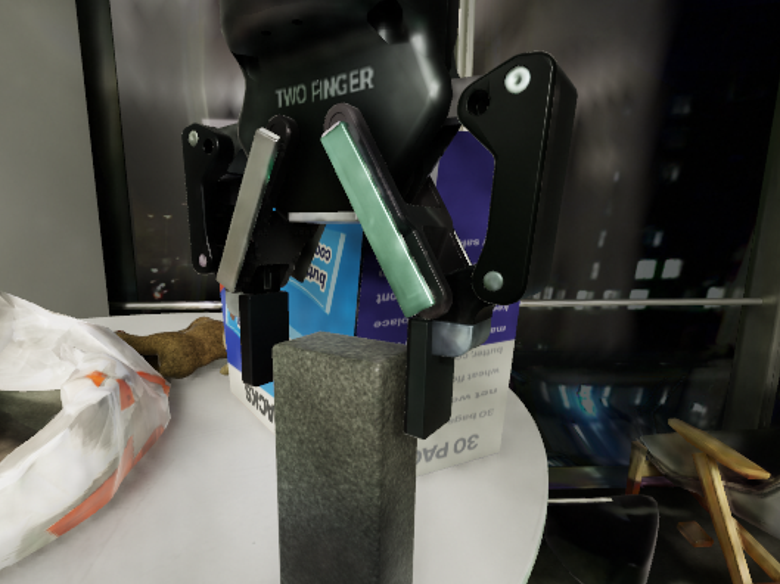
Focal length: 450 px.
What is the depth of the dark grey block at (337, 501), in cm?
18.6
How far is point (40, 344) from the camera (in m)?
0.463
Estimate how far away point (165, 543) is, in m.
0.246
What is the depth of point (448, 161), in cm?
27.2
